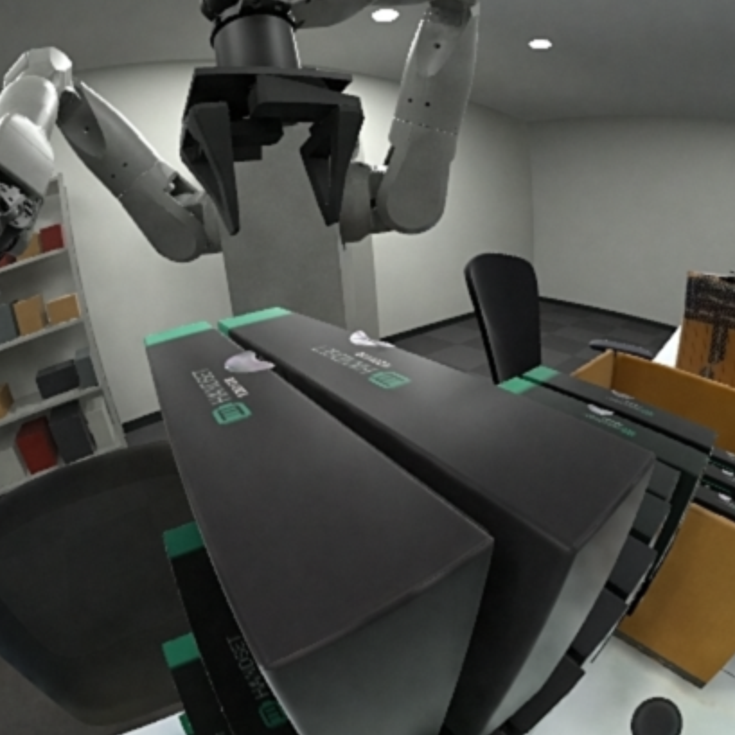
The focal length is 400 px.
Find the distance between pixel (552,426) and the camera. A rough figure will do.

3 inches.

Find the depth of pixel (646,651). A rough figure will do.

13 inches.

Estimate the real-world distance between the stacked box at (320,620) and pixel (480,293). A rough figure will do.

47 inches.

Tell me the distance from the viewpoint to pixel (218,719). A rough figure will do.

7 inches.

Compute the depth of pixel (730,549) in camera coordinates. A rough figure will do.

11 inches.

